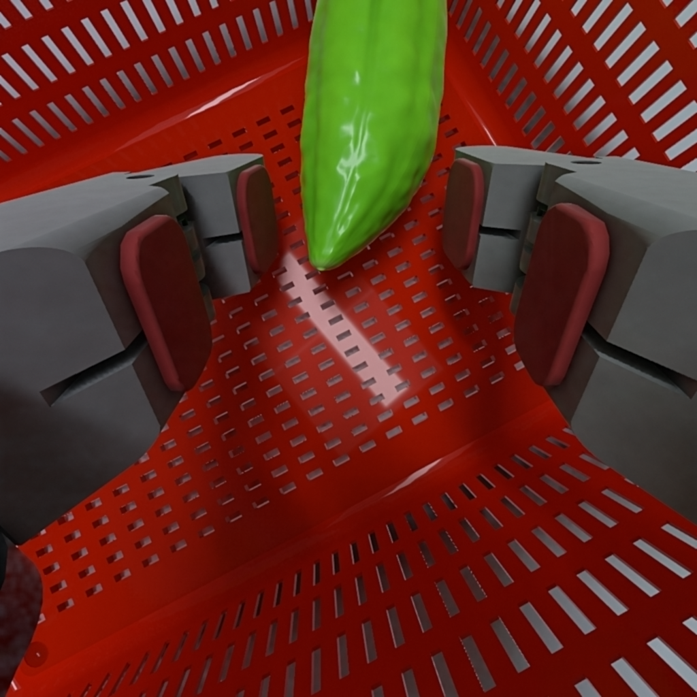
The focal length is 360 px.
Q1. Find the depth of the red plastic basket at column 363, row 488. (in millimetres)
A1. 141 mm

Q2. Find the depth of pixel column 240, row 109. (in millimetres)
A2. 160 mm

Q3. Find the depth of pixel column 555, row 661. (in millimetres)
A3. 67 mm

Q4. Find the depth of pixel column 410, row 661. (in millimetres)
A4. 79 mm

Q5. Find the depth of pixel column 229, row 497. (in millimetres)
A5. 146 mm

